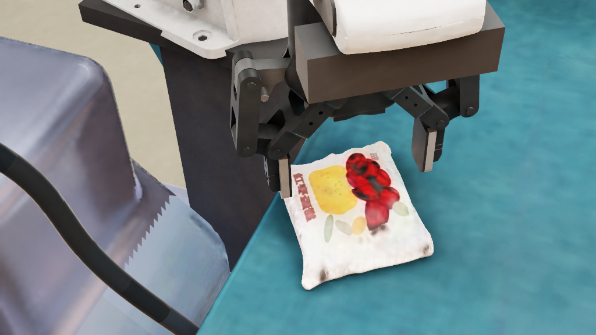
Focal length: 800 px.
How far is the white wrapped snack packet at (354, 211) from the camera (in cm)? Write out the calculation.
Real size ≈ 8.0 cm
Opposite edges: (294, 229), (409, 196)
Size in the image = sqrt((409 - 294)^2 + (229 - 196)^2) = 120 px
Distance from the camera = focal length * real size / size in the image = 800 * 8.0 / 120 = 53.3 cm
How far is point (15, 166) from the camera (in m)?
0.432
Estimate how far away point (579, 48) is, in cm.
68.2
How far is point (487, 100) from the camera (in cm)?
63.9
